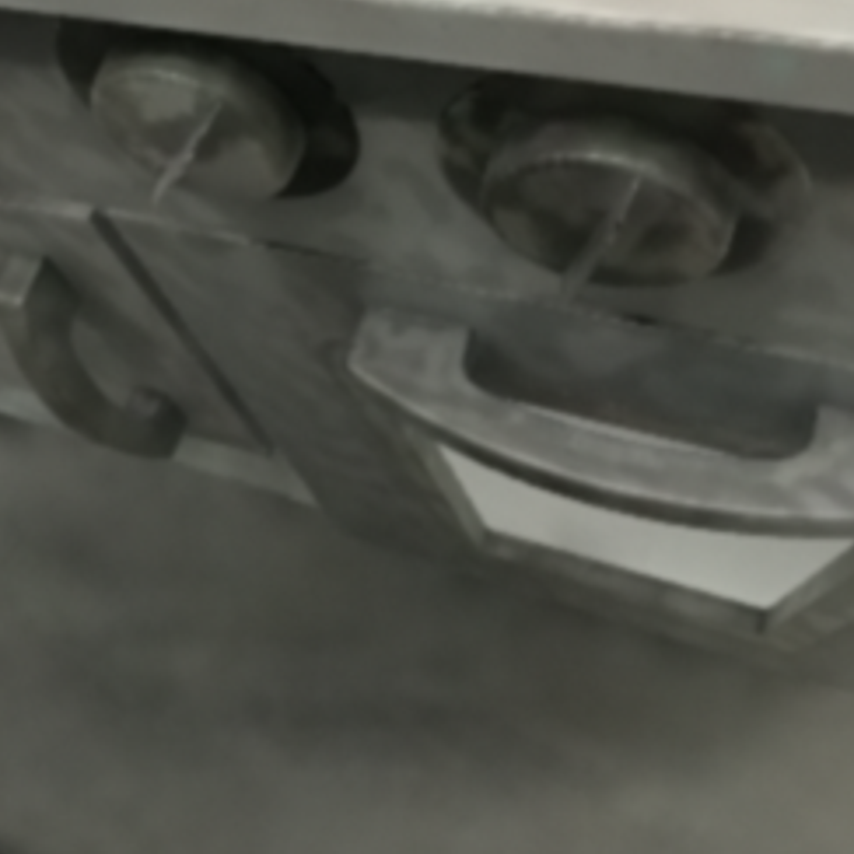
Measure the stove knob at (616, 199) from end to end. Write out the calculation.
Actual span: about 4.0 cm
Opposite edges: (486, 222), (734, 179)
Span in pixels = sqrt((734 - 486)^2 + (222 - 179)^2) = 252 px
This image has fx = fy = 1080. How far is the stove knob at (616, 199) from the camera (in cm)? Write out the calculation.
Depth = focal length * actual span / span in pixels = 1080 * 4.0 / 252 = 17.1 cm
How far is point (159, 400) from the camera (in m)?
0.378
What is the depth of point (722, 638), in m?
0.420
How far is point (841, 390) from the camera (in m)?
0.209
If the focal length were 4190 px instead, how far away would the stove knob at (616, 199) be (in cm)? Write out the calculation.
Depth = focal length * actual span / span in pixels = 4190 * 4.0 / 252 = 66.5 cm
